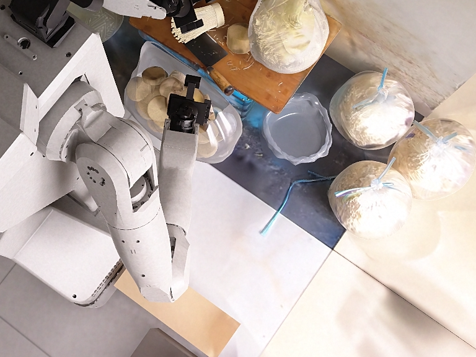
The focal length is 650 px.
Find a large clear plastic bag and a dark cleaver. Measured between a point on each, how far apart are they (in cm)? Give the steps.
Large clear plastic bag: at (278, 59), depth ~ 182.4 cm
Dark cleaver: at (206, 49), depth ~ 197.0 cm
Offset in the image plane ~ 20.1 cm
Depth offset = 197.0 - 182.4 = 14.6 cm
Straight-line distance = sqrt(offset in the image plane**2 + depth offset**2) = sqrt(20.1**2 + 14.6**2) = 24.8 cm
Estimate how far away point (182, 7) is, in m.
1.717
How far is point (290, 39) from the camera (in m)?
1.832
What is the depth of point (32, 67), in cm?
109.0
